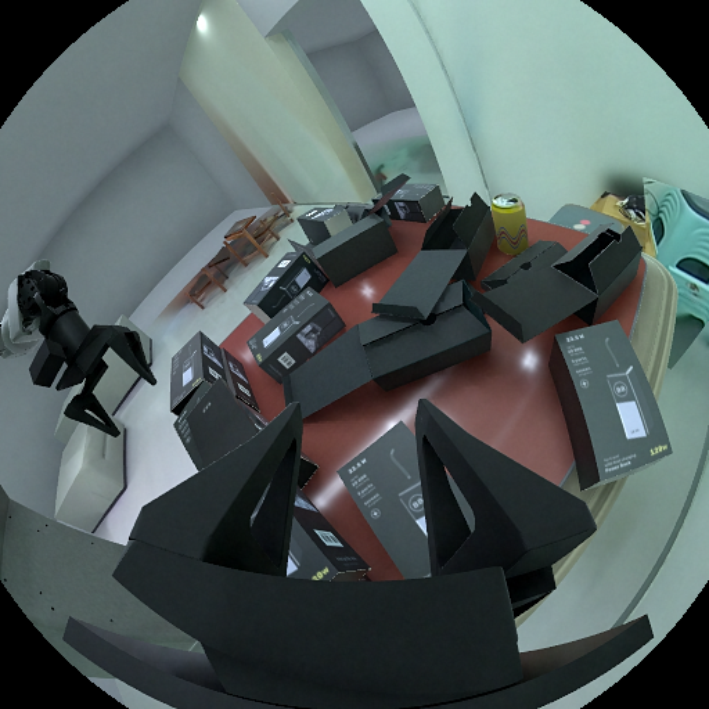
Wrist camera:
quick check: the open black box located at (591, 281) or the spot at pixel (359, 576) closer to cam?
The spot at pixel (359, 576)
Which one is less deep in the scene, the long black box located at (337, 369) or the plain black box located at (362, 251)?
The long black box
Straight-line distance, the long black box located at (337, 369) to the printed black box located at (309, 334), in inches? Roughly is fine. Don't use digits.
Five inches
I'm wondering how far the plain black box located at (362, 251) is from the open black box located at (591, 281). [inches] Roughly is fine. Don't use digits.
Nineteen inches
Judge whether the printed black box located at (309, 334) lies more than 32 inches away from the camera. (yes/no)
No
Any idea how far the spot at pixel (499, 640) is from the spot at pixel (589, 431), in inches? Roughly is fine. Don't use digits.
Eleven inches
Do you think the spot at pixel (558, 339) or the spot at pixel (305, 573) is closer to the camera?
The spot at pixel (305, 573)
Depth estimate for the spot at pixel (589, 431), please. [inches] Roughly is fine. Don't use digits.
Nine inches
